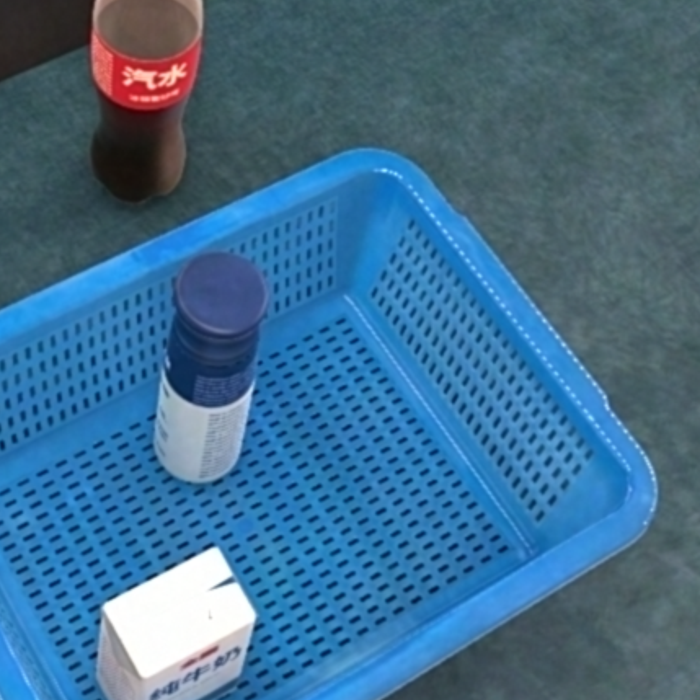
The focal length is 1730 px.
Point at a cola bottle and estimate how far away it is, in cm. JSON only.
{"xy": [154, 2], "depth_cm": 94.6}
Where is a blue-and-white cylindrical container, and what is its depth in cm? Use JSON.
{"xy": [222, 394], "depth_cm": 89.2}
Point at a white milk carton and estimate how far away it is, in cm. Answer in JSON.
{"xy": [159, 624], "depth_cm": 82.5}
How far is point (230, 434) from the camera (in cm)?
93.8
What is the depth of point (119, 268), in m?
0.946
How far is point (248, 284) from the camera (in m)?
0.858
